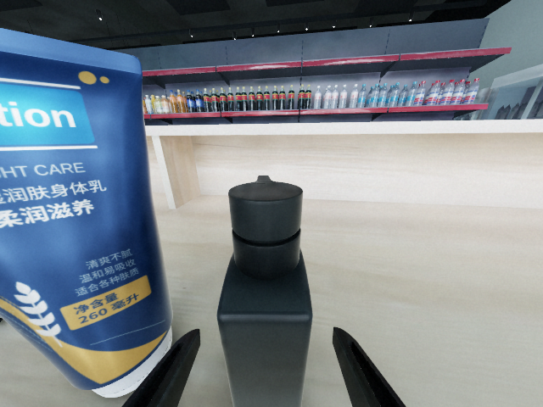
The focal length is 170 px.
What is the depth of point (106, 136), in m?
0.077
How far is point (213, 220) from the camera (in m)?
0.340
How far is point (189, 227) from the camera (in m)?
0.315
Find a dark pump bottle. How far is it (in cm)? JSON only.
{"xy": [258, 283], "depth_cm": 6.8}
